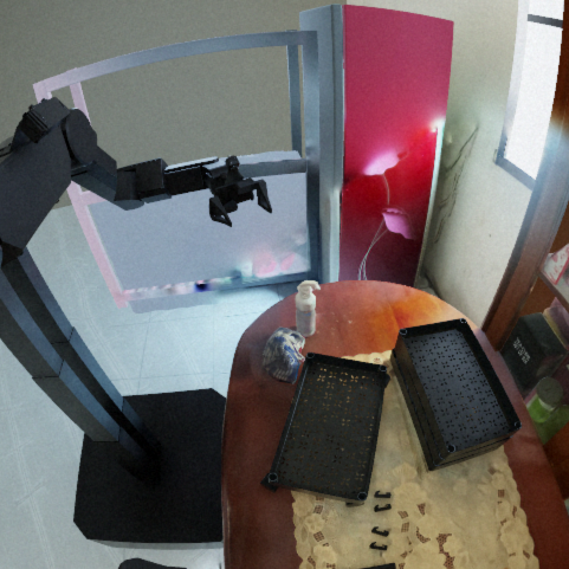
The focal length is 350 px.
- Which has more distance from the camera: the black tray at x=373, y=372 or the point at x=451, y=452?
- That would be the black tray at x=373, y=372.
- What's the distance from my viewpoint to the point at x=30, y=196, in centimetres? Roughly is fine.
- It's roughly 39 cm from the lens.
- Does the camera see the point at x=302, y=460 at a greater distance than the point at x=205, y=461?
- no
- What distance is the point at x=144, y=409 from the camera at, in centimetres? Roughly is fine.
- Estimated at 125 cm.
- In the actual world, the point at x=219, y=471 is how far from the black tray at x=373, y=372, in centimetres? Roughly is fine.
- I get 67 cm.
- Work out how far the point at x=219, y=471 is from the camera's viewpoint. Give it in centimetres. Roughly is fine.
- 107 cm.
